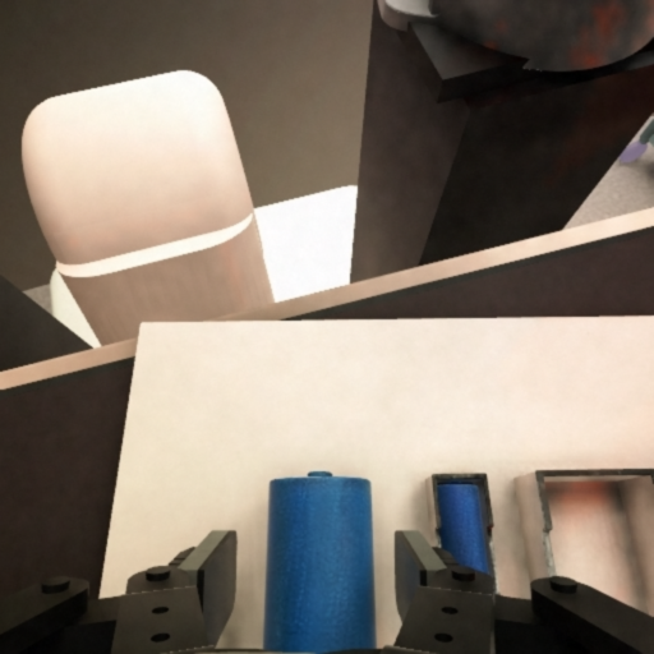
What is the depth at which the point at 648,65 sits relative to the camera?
0.871 feet

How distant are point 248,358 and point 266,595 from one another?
0.08 metres

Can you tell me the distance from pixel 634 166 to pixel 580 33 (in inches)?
60.90

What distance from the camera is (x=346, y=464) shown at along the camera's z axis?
0.571ft

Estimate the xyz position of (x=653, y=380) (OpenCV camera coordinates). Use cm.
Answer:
(12.6, 2.1, 18.6)

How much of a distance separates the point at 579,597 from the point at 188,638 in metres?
0.07

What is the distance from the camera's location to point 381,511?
0.550 feet

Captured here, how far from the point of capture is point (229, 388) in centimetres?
18.5

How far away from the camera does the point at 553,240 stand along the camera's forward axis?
22.1cm

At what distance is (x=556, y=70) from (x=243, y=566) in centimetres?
27.3

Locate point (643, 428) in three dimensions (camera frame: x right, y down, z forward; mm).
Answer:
(117, 38, 179)

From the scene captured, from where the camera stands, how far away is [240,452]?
176 mm

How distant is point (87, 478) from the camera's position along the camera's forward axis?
178 millimetres

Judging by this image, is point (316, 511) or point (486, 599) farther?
point (316, 511)

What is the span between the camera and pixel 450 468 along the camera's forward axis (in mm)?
173

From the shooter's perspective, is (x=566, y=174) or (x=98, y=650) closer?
(x=98, y=650)
